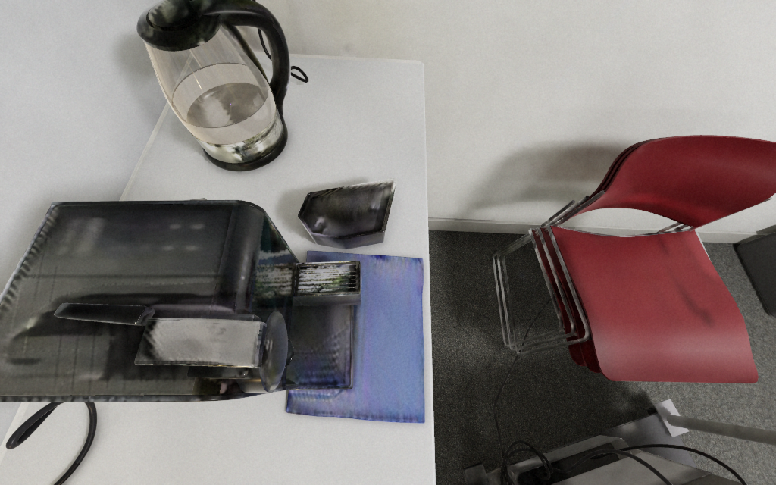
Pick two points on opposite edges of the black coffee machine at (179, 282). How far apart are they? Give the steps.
True size ≈ 17.6 cm
Opposite edges: (179, 200), (181, 401)
Size in pixels = √((181 − 179)² + (401 − 200)²) = 201 px
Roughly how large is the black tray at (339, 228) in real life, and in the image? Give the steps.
True size ≈ 15.0 cm
Opposite edges: (303, 225), (391, 209)
Size in pixels = √((391 − 303)² + (225 − 209)²) = 89 px
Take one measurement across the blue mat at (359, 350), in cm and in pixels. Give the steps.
True size ≈ 24.8 cm
Opposite edges: (355, 418), (366, 254)
Size in pixels = √((366 − 355)² + (418 − 254)²) = 164 px
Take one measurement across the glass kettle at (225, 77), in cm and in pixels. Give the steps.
True size ≈ 20.9 cm
Opposite edges: (168, 102), (288, 51)
Size in pixels = √((288 − 168)² + (102 − 51)²) = 130 px
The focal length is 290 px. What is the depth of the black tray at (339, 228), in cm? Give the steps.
Distance from the camera = focal length × true size / size in pixels = 290 × 15.0 / 89 = 48.9 cm
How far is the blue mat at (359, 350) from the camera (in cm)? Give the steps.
Distance from the camera = focal length × true size / size in pixels = 290 × 24.8 / 164 = 43.9 cm
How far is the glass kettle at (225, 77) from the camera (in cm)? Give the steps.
Distance from the camera = focal length × true size / size in pixels = 290 × 20.9 / 130 = 46.6 cm
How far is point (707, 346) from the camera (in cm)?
82.0
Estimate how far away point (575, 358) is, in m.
0.897
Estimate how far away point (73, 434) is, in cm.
39.8
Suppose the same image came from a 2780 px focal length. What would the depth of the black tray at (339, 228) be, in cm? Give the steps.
Distance from the camera = focal length × true size / size in pixels = 2780 × 15.0 / 89 = 468.5 cm
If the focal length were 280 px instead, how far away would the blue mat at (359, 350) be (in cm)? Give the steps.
Distance from the camera = focal length × true size / size in pixels = 280 × 24.8 / 164 = 42.3 cm
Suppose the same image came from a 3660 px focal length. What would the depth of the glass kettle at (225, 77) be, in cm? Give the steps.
Distance from the camera = focal length × true size / size in pixels = 3660 × 20.9 / 130 = 588.4 cm
